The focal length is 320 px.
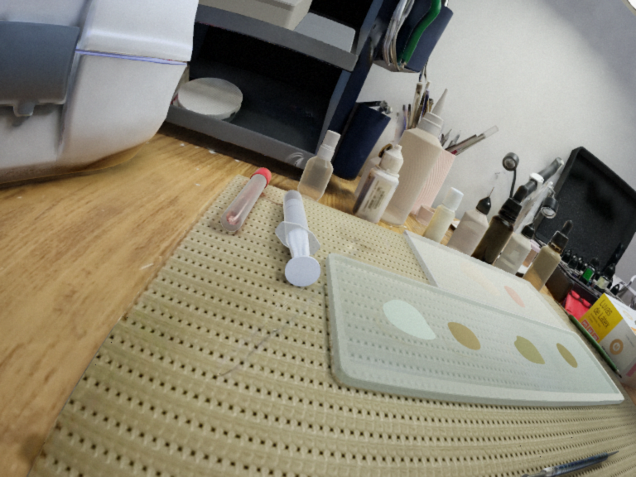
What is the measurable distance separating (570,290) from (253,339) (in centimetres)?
41.6

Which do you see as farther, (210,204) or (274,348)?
(210,204)

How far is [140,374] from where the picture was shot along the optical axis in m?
0.09

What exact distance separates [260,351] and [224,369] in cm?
1.8

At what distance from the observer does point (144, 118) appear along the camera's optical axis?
0.19m

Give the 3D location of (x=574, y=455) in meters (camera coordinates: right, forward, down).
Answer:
(0.142, 0.107, 0.121)

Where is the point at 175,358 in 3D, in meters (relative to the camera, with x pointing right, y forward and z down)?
(-0.049, 0.097, 0.041)

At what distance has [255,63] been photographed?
0.40m

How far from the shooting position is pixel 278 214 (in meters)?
0.23

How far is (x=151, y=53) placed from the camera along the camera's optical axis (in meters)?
0.15

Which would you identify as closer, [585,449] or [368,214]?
[585,449]

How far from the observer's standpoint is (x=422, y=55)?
0.28 m

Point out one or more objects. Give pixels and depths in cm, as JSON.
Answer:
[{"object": "round whitish disc", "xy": [220, 107], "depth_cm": 31.7}, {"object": "needle tip bottle", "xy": [458, 240], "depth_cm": 32.3}]

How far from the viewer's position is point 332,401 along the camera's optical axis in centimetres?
10.8

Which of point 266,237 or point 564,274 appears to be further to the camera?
point 564,274

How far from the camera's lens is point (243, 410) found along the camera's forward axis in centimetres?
9.1

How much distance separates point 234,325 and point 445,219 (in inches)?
9.85

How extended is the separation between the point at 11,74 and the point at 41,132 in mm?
43
